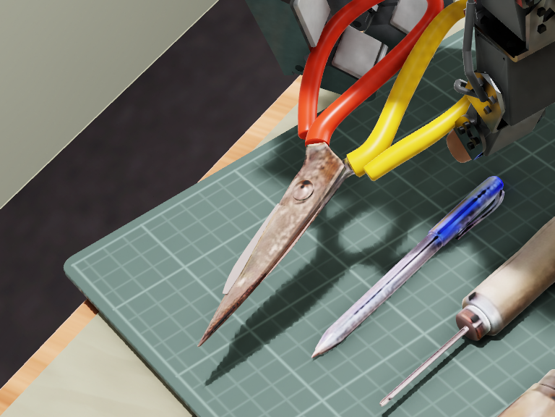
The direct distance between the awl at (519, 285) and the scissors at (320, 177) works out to 108 mm.
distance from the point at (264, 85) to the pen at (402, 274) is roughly 1402 mm
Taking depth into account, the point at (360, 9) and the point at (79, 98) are 1359 mm apart.
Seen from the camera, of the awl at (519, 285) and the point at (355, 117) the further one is the point at (355, 117).
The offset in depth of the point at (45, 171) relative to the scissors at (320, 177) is 1349 mm.
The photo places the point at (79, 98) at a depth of 2170 mm.
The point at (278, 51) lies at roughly 846 mm from the camera.
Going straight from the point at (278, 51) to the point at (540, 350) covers 206 mm.
